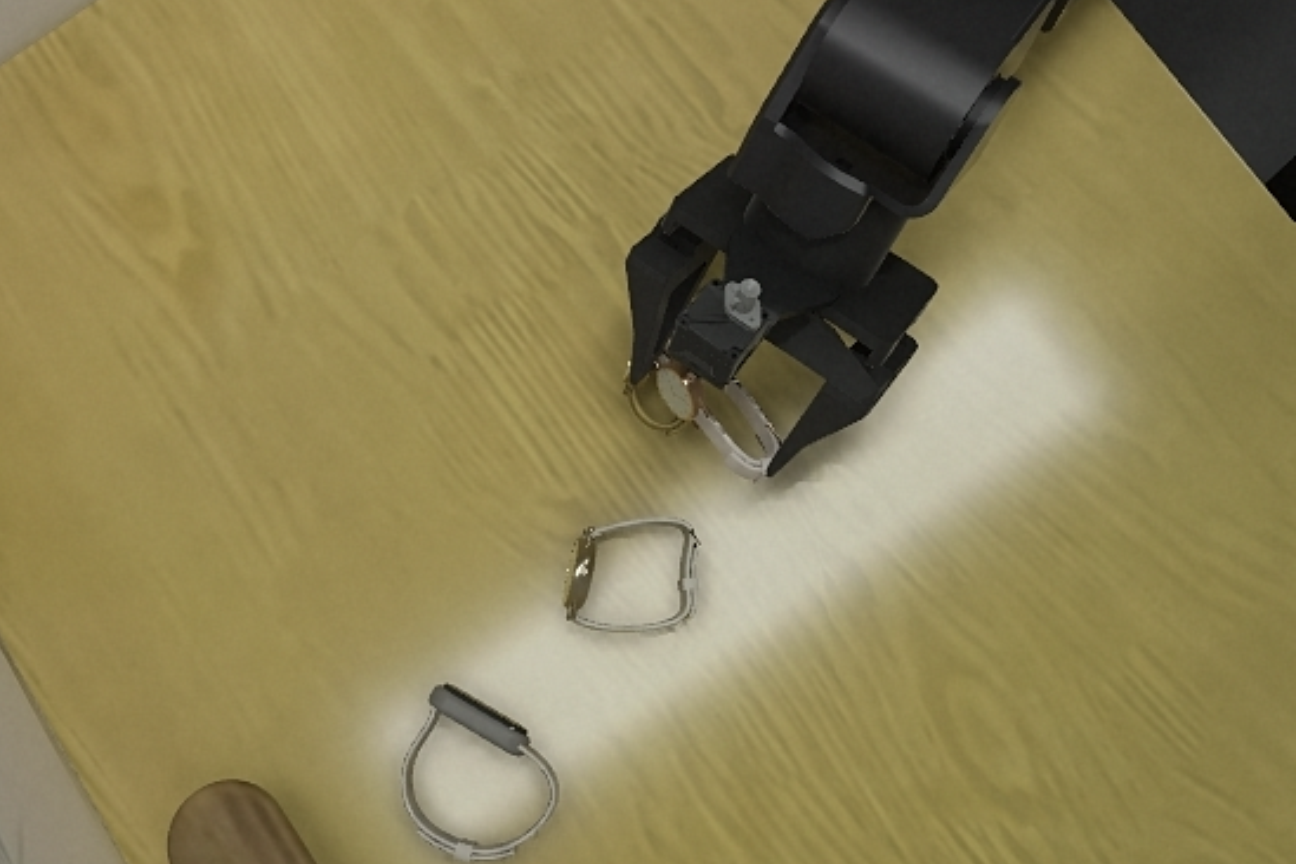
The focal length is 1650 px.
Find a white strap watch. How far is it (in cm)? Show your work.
Position in the image: (690, 584)
Edge pixels: (567, 574), (695, 574)
Size in pixels = 695 − 567 = 128 px
Real size ≈ 5.9 cm
Distance = focal length × real size / size in pixels = 1650 × 5.9 / 128 = 76.1 cm
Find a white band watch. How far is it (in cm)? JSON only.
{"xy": [673, 378], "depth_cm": 70.7}
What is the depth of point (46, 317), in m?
0.810
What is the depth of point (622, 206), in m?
0.795
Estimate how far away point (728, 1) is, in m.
0.813
